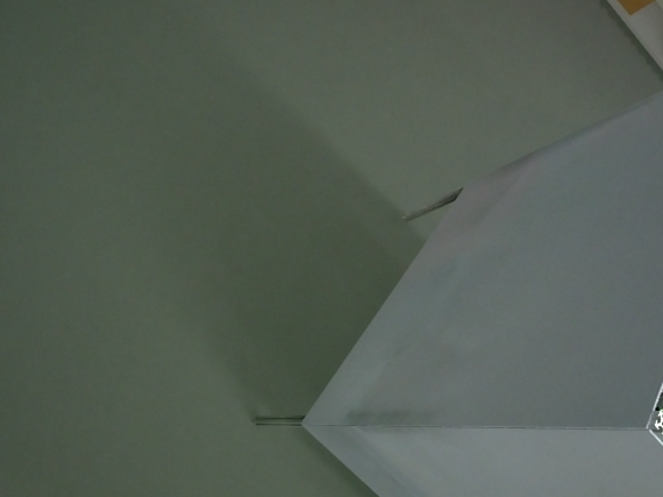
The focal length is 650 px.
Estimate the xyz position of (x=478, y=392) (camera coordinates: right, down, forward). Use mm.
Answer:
(338, 331, 1484)

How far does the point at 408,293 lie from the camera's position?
2.277m

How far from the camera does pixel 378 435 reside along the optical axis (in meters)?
1.783

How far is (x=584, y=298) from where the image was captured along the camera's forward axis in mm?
1452

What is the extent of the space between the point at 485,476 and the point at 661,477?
503 mm

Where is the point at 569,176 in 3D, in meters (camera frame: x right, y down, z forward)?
(0.740, -0.224, 2.011)

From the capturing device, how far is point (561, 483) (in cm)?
136.1

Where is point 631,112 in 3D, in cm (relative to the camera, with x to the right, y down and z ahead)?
(93.9, -42.6, 202.7)

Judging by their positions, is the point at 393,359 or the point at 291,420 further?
the point at 291,420

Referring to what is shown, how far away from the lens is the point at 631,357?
1197 millimetres

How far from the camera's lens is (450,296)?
1998 millimetres

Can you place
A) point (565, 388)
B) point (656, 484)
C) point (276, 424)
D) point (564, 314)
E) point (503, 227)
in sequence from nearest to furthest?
point (656, 484)
point (565, 388)
point (564, 314)
point (503, 227)
point (276, 424)

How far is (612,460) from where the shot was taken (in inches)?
46.37

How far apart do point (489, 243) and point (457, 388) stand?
65.6cm

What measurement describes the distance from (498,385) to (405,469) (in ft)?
1.803

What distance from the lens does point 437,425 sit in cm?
151.0

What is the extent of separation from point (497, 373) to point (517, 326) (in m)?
0.149

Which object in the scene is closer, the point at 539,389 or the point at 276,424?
the point at 539,389

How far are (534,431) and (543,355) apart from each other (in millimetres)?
198

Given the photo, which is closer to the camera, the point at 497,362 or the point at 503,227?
the point at 497,362

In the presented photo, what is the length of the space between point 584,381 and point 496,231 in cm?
92.9

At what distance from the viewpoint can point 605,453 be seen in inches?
46.23

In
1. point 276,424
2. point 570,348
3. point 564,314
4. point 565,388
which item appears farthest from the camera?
point 276,424
